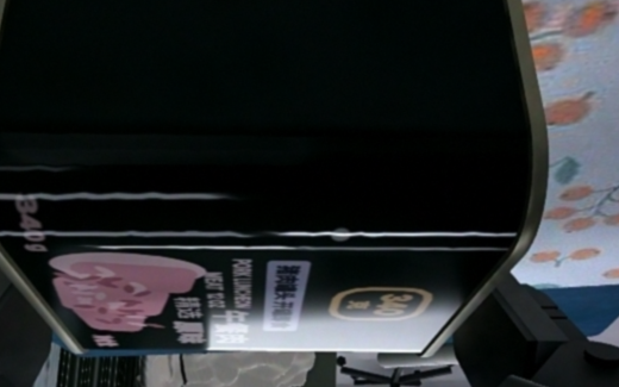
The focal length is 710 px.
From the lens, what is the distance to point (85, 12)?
0.111 m

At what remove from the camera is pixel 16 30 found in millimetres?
108

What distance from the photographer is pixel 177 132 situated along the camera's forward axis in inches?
4.02

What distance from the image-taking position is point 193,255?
11.2 cm

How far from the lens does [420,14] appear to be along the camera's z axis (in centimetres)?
11.5

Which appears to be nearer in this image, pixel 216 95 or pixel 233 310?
pixel 216 95

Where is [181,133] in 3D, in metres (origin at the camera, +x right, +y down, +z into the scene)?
(-0.019, -0.009, 0.102)

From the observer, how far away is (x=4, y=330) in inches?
4.55

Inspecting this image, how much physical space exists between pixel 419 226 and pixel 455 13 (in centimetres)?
3.5

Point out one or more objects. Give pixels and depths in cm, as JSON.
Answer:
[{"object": "black rectangular tin", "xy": [239, 92], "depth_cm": 10.6}]

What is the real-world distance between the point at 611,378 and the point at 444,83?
0.048m

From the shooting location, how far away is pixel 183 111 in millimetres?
103

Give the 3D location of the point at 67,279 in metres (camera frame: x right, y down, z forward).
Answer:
(-0.042, 0.015, 0.121)

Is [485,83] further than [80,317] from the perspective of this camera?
No

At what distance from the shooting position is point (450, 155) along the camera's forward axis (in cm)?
10.5
